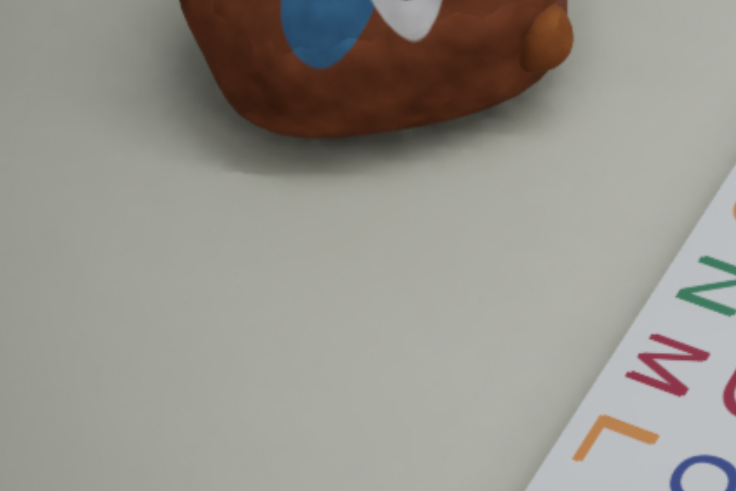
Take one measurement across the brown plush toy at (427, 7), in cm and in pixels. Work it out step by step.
True size ≈ 9.6 cm
Opposite edges: (180, 7), (566, 7)
Size in the image = 566 − 180 = 386 px
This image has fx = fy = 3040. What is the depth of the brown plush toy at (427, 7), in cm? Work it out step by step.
Depth = focal length × true size ÷ size in the image = 3040 × 9.6 ÷ 386 = 75.6 cm
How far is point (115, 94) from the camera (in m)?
0.786
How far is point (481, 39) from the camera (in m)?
0.745
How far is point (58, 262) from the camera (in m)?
0.749
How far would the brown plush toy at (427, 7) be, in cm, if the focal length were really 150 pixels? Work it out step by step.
Depth = focal length × true size ÷ size in the image = 150 × 9.6 ÷ 386 = 3.7 cm
